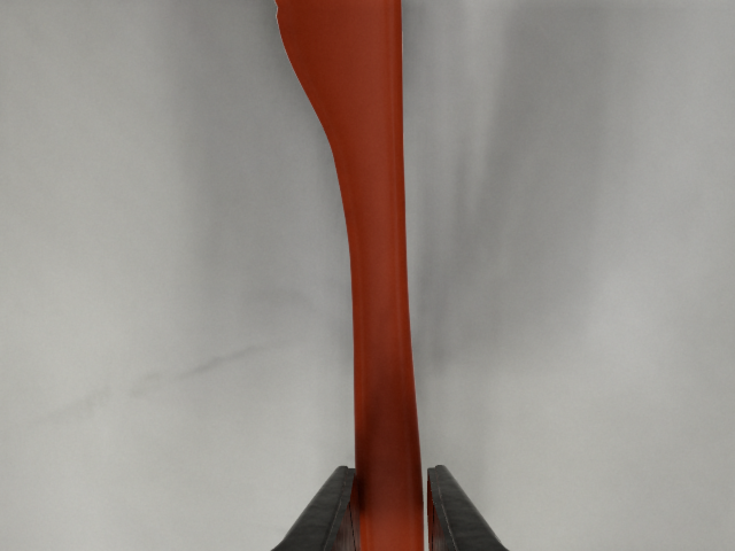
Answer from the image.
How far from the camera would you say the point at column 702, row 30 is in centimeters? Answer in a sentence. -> In camera coordinates, the point at column 702, row 30 has a depth of 13.4 centimeters.
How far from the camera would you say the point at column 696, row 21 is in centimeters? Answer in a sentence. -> In camera coordinates, the point at column 696, row 21 has a depth of 13.3 centimeters.
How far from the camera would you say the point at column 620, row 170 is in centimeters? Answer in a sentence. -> In camera coordinates, the point at column 620, row 170 has a depth of 14.6 centimeters.
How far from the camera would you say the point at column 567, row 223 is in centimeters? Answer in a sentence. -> In camera coordinates, the point at column 567, row 223 has a depth of 15.1 centimeters.
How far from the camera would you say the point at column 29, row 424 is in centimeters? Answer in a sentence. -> In camera coordinates, the point at column 29, row 424 has a depth of 17.6 centimeters.
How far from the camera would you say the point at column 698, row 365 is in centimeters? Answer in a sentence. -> In camera coordinates, the point at column 698, row 365 has a depth of 16.5 centimeters.
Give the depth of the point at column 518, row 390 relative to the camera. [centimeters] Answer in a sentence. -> The point at column 518, row 390 lies at roughly 16.9 centimeters from the camera.
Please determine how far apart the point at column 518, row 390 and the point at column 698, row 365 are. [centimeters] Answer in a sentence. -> The point at column 518, row 390 and the point at column 698, row 365 sit about 3.4 centimeters from each other.
